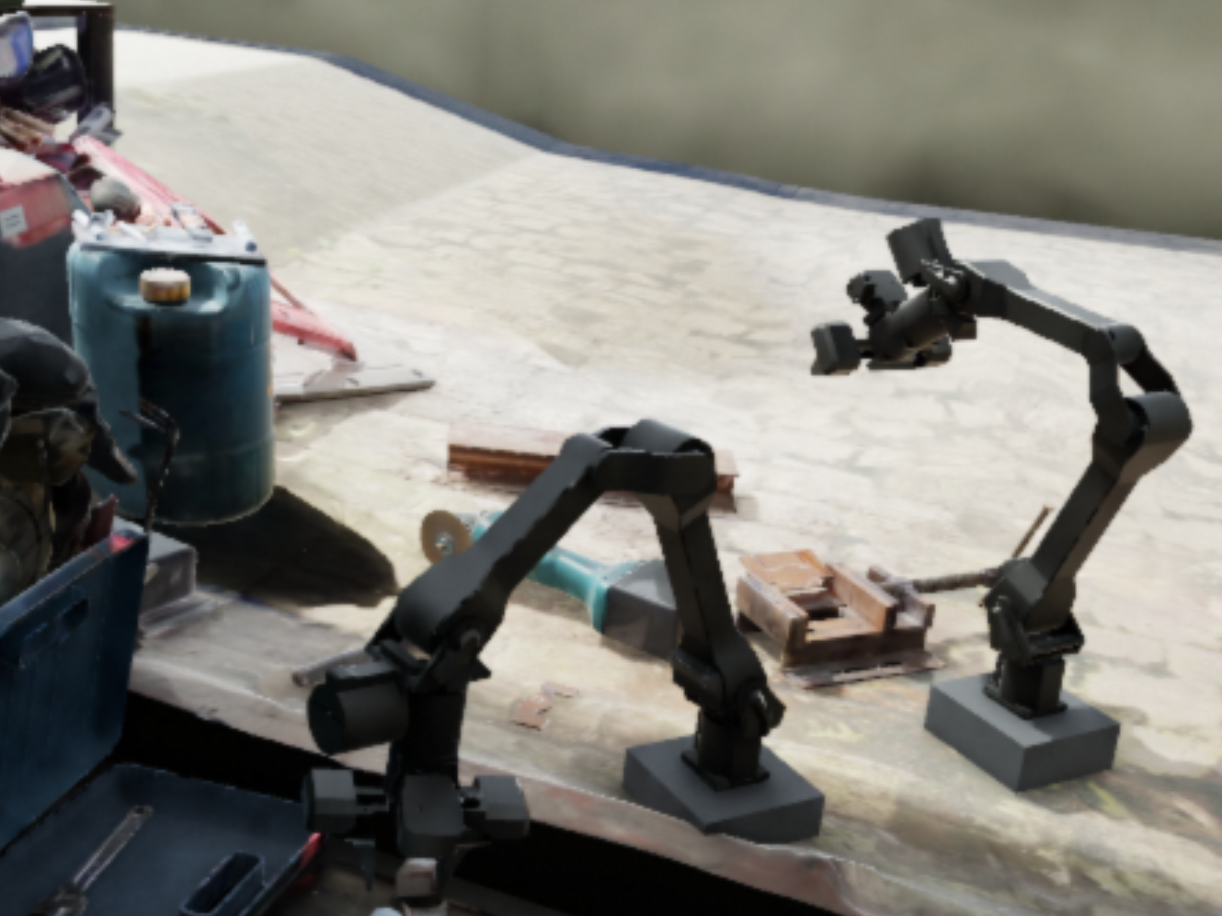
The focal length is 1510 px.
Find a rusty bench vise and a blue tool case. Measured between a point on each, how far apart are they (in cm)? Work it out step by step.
Rusty bench vise: pixel (809, 635), depth ~ 182.5 cm
Blue tool case: pixel (155, 900), depth ~ 137.9 cm
Difference across the image ~ 72.6 cm
Depth difference = 182.5 - 137.9 = 44.6 cm
Distance = sqrt(difference across the image**2 + depth difference**2) = sqrt(72.6**2 + 44.6**2) = 85.2 cm
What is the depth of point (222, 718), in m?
1.539
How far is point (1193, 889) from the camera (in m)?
1.455
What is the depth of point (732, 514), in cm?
229.7
